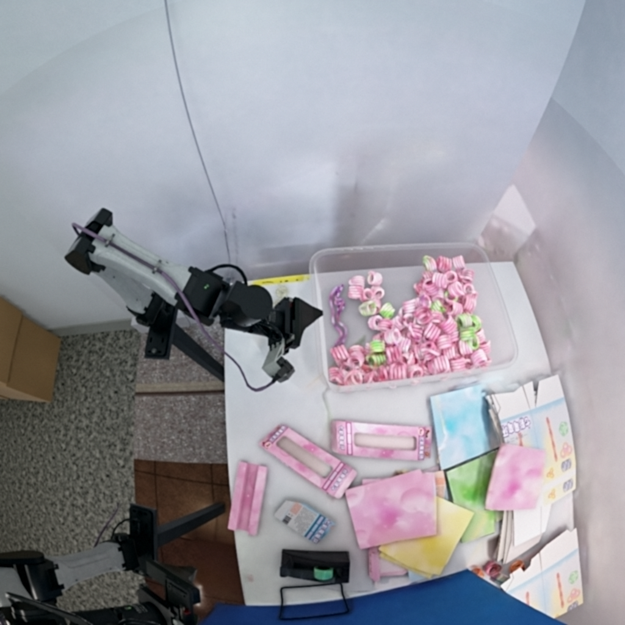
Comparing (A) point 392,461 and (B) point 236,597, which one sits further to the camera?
(B) point 236,597

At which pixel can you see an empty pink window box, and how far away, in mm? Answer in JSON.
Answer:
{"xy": [398, 436], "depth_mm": 640}

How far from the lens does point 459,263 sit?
2.335ft

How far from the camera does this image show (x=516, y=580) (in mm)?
412

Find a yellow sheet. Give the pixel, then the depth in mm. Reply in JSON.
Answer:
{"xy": [422, 548], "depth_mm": 508}

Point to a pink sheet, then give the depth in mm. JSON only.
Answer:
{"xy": [517, 493], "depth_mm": 524}

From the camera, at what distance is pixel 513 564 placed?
1.545ft

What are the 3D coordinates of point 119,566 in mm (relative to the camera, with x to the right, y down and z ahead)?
(-397, 522, 386)

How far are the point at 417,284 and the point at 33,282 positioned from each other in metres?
1.603

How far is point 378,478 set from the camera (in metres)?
0.597

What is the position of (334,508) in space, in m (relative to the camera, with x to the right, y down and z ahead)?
(0.049, 0.443, 0.594)

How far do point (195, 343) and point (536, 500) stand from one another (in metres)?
1.127

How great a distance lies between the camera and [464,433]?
2.041 ft

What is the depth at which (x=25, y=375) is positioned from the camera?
1.155 metres

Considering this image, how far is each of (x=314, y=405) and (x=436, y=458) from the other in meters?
0.325

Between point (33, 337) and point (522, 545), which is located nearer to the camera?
point (522, 545)

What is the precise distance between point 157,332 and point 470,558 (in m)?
1.023

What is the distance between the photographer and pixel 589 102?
0.380 metres

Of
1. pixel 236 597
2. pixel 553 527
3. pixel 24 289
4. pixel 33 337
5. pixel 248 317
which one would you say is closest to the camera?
pixel 248 317

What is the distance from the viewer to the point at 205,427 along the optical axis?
4.241ft
